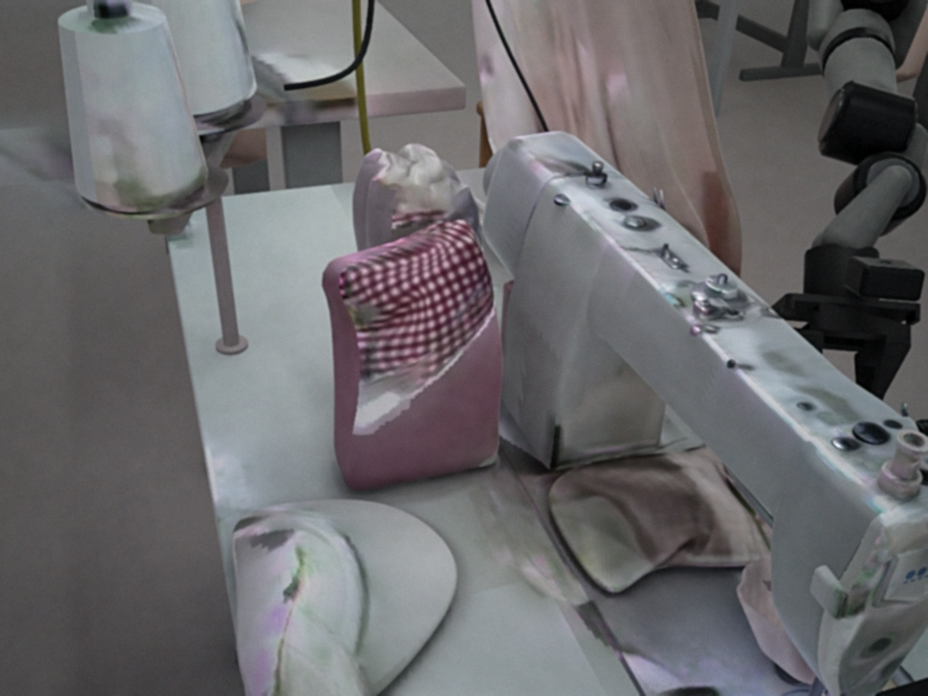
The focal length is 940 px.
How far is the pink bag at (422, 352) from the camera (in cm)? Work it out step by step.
Real span ~ 13.2 cm
Opposite edges: (333, 366), (501, 341)
Span in pixels = sqrt((501 - 333)**2 + (366 - 341)**2) = 170 px
Distance from the camera = focal length * real span / span in pixels = 940 * 13.2 / 170 = 73.0 cm
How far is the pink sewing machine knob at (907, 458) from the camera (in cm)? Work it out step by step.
Real span ~ 3.3 cm
Opposite edges: (893, 495), (918, 432)
Span in pixels = sqrt((918 - 893)**2 + (495 - 432)**2) = 68 px
Distance from the camera = focal length * real span / span in pixels = 940 * 3.3 / 68 = 45.6 cm
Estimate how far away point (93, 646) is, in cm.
157.2
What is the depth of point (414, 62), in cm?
172.8
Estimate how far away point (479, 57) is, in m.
1.16
